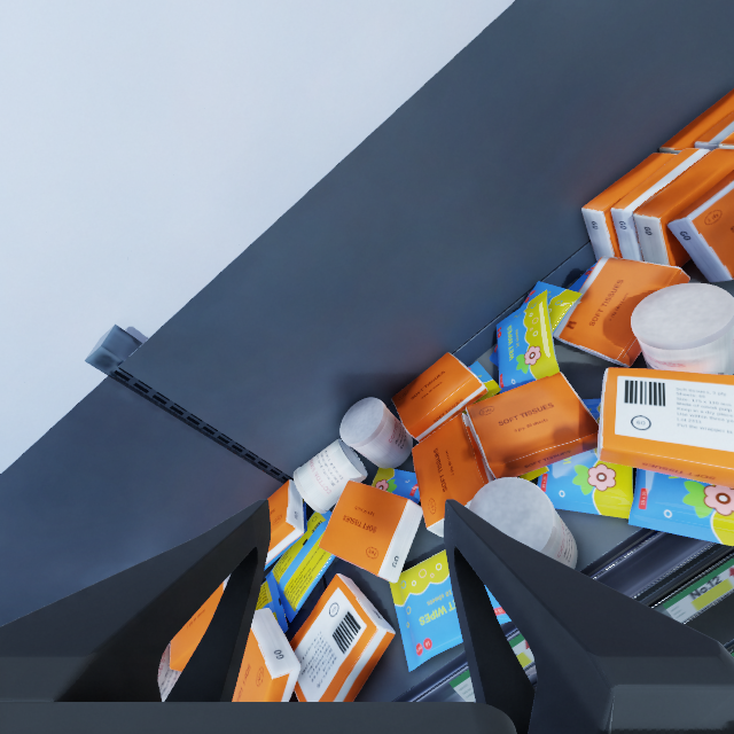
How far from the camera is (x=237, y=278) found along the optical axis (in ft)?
1.397

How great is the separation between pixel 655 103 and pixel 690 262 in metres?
0.198

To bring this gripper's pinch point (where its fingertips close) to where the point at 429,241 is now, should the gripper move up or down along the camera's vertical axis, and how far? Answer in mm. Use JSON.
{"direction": "up", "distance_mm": 202}

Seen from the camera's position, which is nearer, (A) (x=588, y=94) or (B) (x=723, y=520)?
(B) (x=723, y=520)

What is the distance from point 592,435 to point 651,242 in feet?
0.861

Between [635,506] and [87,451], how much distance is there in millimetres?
600

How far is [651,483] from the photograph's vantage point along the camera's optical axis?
0.340m

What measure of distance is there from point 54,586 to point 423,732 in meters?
0.765

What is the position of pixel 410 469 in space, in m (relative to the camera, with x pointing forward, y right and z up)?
(0.528, 0.059, -0.141)

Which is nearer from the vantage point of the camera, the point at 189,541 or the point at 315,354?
the point at 189,541

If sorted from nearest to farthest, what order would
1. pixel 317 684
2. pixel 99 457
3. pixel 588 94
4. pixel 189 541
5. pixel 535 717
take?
pixel 535 717 < pixel 189 541 < pixel 317 684 < pixel 588 94 < pixel 99 457

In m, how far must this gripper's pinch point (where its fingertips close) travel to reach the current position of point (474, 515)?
0.039

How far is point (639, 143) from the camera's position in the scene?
19.27 inches

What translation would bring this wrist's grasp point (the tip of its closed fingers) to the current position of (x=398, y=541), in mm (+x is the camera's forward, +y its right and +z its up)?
(300, 38, -145)

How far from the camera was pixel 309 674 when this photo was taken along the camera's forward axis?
0.399 meters

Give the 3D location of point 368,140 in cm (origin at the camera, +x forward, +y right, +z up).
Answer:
(39.7, 0.2, 23.4)

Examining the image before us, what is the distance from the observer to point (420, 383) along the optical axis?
0.542 meters

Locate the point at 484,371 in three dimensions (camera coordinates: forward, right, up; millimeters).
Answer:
(541, 165, -6)

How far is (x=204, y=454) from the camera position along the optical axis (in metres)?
0.526

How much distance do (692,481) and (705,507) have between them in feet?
0.074

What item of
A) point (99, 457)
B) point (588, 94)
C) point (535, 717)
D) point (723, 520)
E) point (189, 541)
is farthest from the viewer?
point (99, 457)

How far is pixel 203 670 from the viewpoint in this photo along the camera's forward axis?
8.9 cm

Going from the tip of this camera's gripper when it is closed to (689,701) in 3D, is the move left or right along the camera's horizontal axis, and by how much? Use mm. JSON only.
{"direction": "right", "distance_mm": 41}

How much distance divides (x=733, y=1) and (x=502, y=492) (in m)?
0.612

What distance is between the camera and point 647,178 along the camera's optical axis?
47.4 cm

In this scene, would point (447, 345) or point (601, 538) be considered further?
point (447, 345)

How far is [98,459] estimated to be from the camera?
0.485 metres
